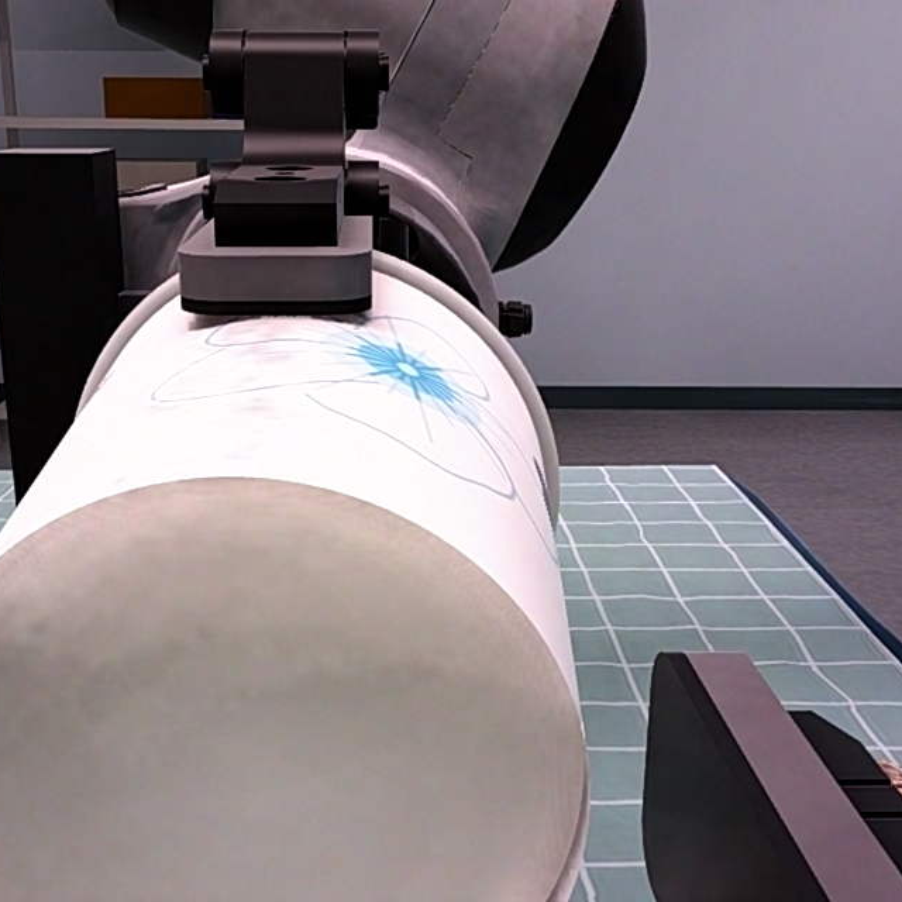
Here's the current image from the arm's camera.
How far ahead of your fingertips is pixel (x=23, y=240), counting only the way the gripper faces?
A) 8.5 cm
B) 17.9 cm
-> B)
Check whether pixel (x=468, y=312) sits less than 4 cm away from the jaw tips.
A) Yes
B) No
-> B)
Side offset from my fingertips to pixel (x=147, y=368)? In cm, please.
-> left by 1.5 cm
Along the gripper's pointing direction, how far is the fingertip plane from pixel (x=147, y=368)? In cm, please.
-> 3.0 cm
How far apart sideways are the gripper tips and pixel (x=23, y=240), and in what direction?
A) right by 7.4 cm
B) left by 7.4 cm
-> B)
